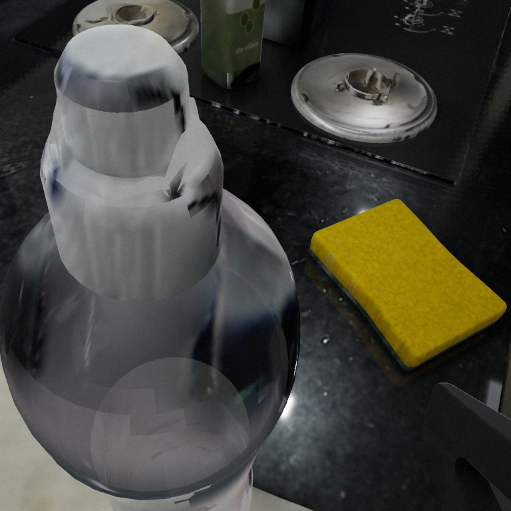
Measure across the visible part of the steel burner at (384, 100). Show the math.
Physical size: about 13.3 cm
Opposite edges: (291, 85), (437, 110)
Size in the image = sqrt((437 - 291)^2 + (110 - 85)^2) = 148 px
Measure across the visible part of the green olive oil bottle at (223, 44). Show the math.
Physical size: about 5.6 cm
Opposite edges: (200, 44), (261, 44)
Size in the image = 261 - 200 = 61 px
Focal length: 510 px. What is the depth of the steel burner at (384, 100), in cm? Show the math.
Distance = focal length * physical size / size in the image = 510 * 13.3 / 148 = 45.8 cm
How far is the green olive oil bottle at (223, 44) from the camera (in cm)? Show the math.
Distance = focal length * physical size / size in the image = 510 * 5.6 / 61 = 46.8 cm
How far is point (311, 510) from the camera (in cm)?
25.4
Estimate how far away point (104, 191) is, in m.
0.07
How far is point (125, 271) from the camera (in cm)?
7.9
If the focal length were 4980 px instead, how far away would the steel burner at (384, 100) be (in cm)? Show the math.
Distance = focal length * physical size / size in the image = 4980 * 13.3 / 148 = 447.5 cm
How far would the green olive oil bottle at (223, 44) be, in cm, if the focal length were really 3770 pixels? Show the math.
Distance = focal length * physical size / size in the image = 3770 * 5.6 / 61 = 346.1 cm
